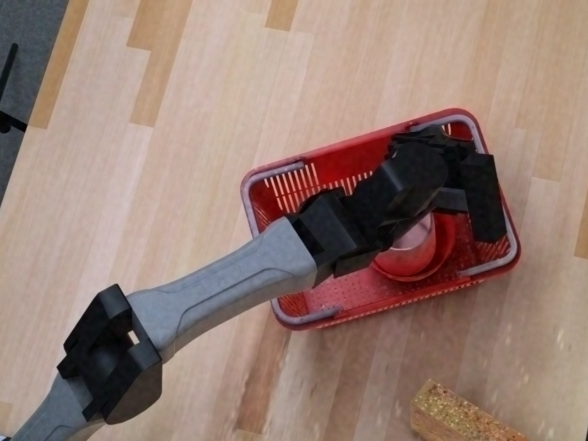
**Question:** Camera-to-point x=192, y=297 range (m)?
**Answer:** 1.45 m.

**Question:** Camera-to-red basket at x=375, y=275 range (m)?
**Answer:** 1.83 m.

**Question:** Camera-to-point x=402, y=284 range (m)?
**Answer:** 1.82 m.

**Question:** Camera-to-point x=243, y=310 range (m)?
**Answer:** 1.50 m.

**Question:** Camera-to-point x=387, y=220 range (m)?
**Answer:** 1.50 m.

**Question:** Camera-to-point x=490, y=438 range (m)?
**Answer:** 1.63 m.

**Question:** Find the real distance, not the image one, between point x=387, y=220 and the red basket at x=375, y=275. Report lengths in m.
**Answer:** 0.33 m.

